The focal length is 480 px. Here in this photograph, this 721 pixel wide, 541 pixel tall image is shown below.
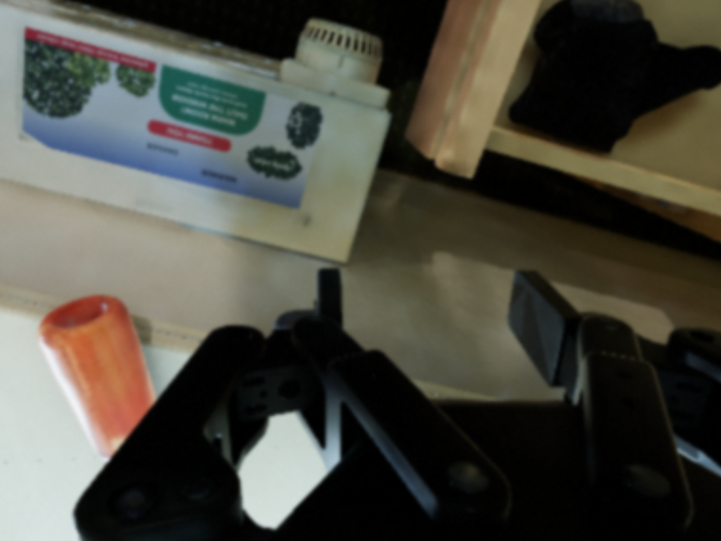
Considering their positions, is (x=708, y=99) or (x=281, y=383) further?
(x=708, y=99)

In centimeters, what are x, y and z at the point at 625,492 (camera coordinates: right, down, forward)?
(3.6, 3.1, 7.0)

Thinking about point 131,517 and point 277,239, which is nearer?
point 131,517

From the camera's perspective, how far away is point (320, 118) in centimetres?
33.5

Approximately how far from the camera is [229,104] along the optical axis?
0.33 meters

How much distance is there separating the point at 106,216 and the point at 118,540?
32.0 cm

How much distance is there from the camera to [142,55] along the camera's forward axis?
30.9 cm

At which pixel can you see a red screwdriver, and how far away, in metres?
[76,345], 0.165 metres

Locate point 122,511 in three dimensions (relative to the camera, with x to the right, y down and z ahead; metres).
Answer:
(-0.035, 0.034, 0.066)

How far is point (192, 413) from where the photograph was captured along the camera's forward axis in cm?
8.7

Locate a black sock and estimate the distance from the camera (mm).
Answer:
[619, 46], 340 mm

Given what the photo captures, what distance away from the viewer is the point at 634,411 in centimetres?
8.6

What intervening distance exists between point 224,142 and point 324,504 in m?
0.31

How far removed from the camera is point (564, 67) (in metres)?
0.35

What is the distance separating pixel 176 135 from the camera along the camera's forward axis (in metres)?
0.33

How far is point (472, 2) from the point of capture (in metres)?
0.32

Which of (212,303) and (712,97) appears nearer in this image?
(212,303)

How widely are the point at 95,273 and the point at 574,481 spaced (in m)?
0.26

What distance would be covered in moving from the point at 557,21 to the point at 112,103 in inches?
12.60
